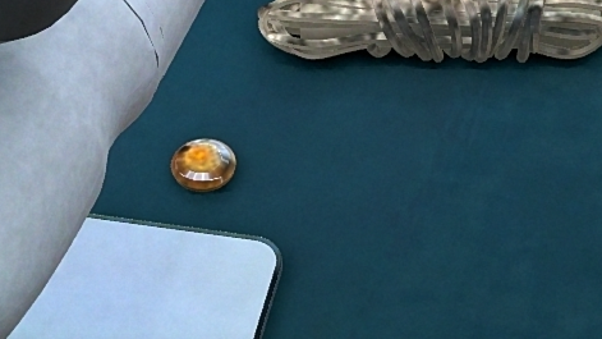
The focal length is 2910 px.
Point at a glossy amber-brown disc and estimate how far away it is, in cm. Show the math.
Pixel: (205, 163)
Edges: (171, 165), (234, 165)
Apparent span = 234 − 171 = 63 px
Physical span ≈ 2.9 cm
Distance from the camera = focal length × physical span ÷ apparent span = 2910 × 2.9 ÷ 63 = 134.0 cm
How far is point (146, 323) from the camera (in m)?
1.282
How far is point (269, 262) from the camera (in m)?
1.302
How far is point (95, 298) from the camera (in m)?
1.292
